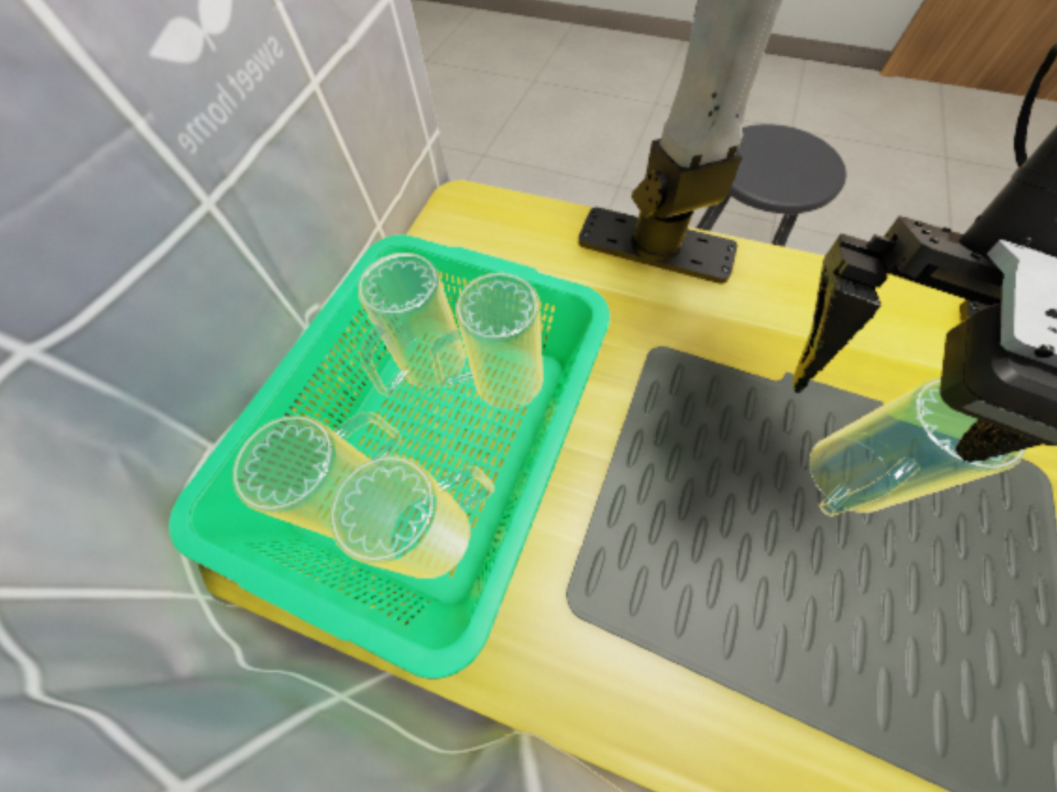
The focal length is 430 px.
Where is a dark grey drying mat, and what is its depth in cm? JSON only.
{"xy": [731, 594], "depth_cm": 37.6}
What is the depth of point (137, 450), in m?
0.339
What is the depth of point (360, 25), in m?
0.416
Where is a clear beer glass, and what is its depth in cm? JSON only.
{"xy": [403, 528], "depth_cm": 28.0}
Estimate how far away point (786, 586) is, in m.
0.377
